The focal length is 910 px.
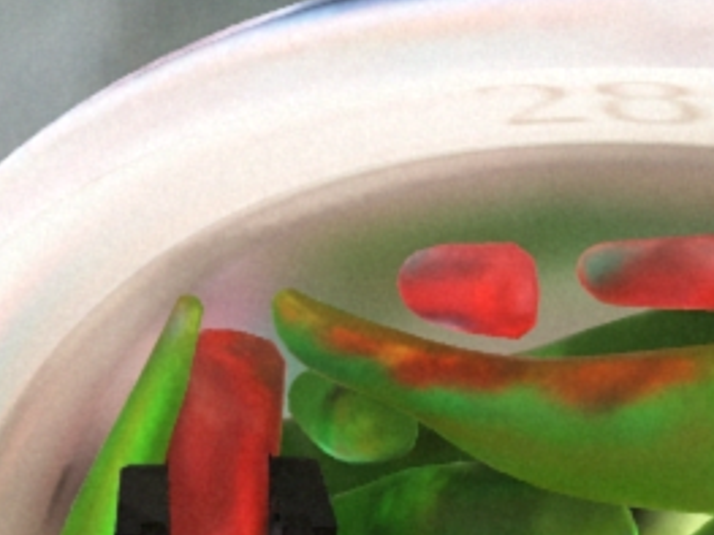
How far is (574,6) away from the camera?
88mm

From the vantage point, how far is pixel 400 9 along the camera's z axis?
3.72 inches

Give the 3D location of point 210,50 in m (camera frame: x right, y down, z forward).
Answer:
(-0.017, -0.026, 0.104)

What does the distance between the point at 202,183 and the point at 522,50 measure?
53mm

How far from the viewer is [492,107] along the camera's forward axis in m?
0.109

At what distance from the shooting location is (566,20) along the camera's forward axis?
8.8cm

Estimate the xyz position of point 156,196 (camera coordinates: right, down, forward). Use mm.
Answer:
(-28, -10, 126)

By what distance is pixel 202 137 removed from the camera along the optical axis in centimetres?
10.8

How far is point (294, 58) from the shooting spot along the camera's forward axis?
0.099 metres

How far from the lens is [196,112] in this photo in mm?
104

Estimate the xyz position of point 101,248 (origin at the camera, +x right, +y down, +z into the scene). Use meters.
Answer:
(-0.039, -0.003, 0.136)

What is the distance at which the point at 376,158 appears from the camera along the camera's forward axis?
0.126 meters

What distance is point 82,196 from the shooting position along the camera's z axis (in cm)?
11.7
